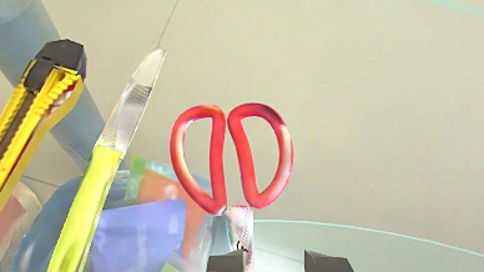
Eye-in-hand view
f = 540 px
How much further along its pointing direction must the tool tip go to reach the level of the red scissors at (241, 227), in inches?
3.5 inches

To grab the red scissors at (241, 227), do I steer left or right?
left

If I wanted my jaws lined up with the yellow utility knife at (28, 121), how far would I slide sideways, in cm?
14.6 centimeters left

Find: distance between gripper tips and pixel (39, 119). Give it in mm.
185 millimeters

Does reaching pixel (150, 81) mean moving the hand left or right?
left

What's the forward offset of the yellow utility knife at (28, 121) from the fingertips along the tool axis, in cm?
10.9 centimeters

